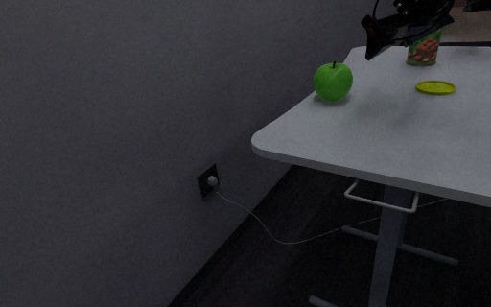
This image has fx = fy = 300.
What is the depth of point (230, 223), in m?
1.16
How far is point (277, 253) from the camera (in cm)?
114.6
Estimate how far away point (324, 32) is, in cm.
154.3
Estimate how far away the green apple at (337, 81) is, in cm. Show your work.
Actual span ≈ 7.6 cm
Endpoints: (313, 81), (352, 81)
Span in pixels = 352 - 313 = 39 px
Depth = focal length × actual span / span in pixels = 300 × 7.6 / 39 = 58.5 cm
